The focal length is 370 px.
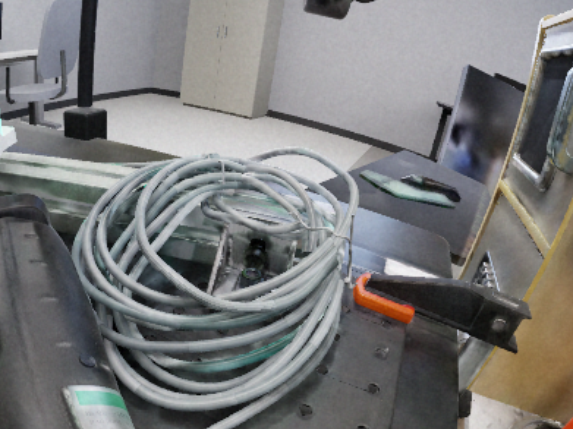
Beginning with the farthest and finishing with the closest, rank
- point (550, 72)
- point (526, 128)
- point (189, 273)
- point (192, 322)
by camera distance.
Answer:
1. point (526, 128)
2. point (550, 72)
3. point (189, 273)
4. point (192, 322)

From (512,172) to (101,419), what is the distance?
571 millimetres

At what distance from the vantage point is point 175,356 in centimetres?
14.7

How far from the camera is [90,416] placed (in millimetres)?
80

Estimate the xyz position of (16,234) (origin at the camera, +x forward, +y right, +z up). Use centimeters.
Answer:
(13.2, -11.5, -0.6)

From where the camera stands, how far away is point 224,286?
0.621 feet

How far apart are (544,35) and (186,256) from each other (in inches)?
22.38

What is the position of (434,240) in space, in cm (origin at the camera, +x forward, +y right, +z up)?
(34.5, 14.4, -2.3)

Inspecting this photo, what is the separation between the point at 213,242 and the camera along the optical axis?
211mm

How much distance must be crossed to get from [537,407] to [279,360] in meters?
0.40

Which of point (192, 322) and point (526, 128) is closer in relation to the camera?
point (192, 322)

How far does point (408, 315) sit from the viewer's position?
0.641 feet

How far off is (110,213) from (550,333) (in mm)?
405

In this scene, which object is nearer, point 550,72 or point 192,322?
point 192,322

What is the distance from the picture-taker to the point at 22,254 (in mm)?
122

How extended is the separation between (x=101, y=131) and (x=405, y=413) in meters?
0.49

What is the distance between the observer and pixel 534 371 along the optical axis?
327 millimetres

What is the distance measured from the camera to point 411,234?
34.5 centimetres

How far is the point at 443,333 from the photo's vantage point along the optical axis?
0.22 metres

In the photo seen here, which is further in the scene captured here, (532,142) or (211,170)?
(532,142)

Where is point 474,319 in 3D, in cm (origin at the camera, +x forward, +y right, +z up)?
(19.0, 10.8, -5.6)

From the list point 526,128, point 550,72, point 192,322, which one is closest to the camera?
point 192,322

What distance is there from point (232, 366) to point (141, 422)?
41 millimetres
